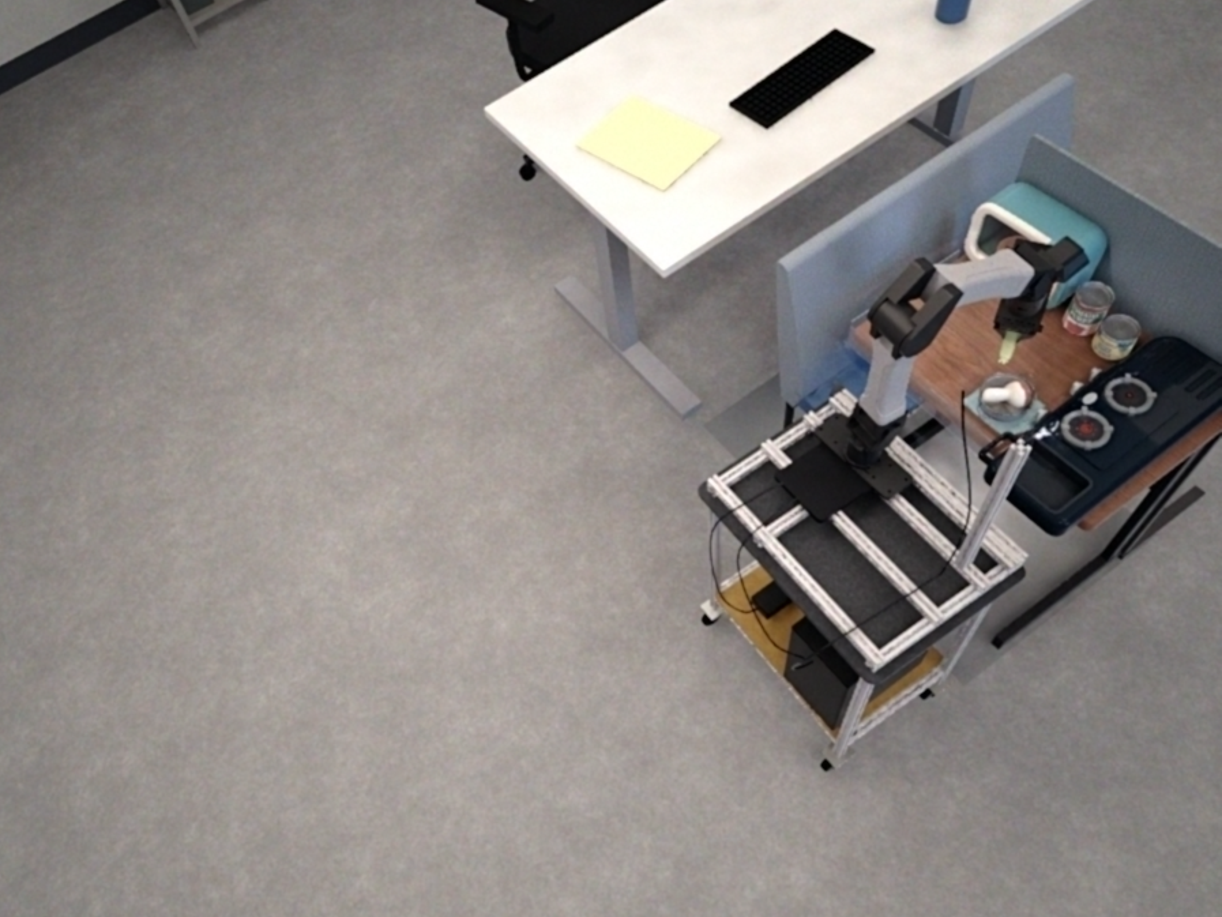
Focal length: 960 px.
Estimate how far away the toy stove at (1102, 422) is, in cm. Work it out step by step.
True span ~ 20.8 cm
Edge pixels: (1073, 383), (1141, 474)
Span in pixels = sqrt((1141 - 1073)**2 + (474 - 383)**2) = 114 px
Distance from the camera = focal length * true span / span in pixels = 960 * 20.8 / 114 = 175.2 cm
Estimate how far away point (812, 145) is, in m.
2.23
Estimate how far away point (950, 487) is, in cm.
177.2
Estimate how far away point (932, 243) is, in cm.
207.6
